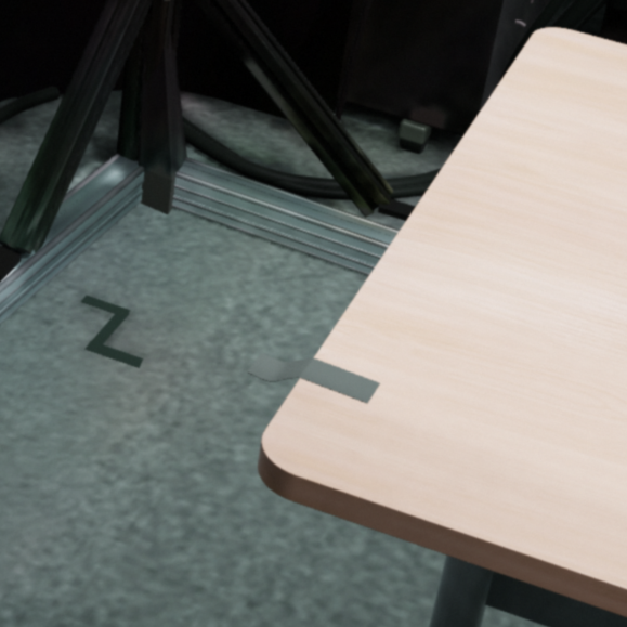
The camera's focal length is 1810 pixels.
Find the depth of the grey tape strip at pixel (337, 379).
[1] 0.6 m [2] 0.9 m
Answer: 2
camera distance: the spot at pixel (469, 616) less than the spot at pixel (347, 321)?
[1] Yes [2] No
Answer: 2
What distance is there between the spot at pixel (439, 60) and the grey tape strip at pixel (337, 379)?
[1] 0.3 m [2] 0.7 m [3] 3.5 m [4] 1.6 m
Answer: 4
Quick sanity check: the spot at pixel (161, 155) more than 6 m out from the camera?
[1] Yes [2] No
Answer: 2
Which is closer: the spot at pixel (439, 60), the spot at pixel (41, 358)?
[1] the spot at pixel (41, 358) [2] the spot at pixel (439, 60)
Answer: 1
